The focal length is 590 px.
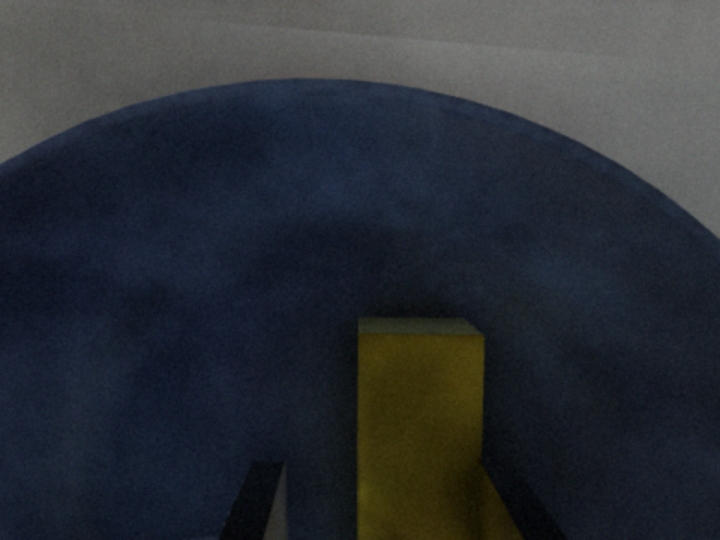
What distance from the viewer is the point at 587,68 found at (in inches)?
5.81

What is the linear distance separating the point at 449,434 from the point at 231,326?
0.193ft

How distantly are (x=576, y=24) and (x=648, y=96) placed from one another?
2.5cm

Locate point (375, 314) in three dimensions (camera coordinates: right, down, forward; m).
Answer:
(0.004, 0.011, 0.146)

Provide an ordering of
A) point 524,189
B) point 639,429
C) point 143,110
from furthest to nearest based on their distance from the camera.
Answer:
point 639,429 → point 524,189 → point 143,110

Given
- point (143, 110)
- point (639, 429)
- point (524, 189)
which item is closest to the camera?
point (143, 110)

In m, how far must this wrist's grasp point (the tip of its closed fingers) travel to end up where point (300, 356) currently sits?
0.040

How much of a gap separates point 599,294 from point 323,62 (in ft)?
0.277

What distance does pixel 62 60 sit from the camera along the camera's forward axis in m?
0.146

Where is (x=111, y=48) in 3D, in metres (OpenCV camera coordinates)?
(-0.061, -0.055, 0.146)

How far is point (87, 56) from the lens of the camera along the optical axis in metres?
0.146

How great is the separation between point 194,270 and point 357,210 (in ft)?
0.138

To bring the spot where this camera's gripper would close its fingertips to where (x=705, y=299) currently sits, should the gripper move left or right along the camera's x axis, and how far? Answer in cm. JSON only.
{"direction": "right", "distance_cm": 5.0}

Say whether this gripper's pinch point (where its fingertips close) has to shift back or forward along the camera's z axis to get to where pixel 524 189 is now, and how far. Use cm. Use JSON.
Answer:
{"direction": "back", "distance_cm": 2.0}

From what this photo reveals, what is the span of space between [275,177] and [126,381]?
6.7 cm

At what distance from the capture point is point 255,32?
146mm

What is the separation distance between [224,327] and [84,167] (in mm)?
63

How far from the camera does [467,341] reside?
0.400ft

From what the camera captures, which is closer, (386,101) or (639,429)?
(386,101)

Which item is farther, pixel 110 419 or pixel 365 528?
pixel 110 419

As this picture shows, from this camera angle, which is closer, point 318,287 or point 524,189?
point 524,189

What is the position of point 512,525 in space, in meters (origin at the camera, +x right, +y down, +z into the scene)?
(0.025, 0.042, 0.098)

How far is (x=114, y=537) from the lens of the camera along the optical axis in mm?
149

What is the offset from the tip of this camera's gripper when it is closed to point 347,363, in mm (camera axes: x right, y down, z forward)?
(-8, -27, 21)

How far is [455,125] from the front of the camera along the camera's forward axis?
0.087 m

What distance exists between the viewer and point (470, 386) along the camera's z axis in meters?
0.123

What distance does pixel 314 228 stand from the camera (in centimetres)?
14.0
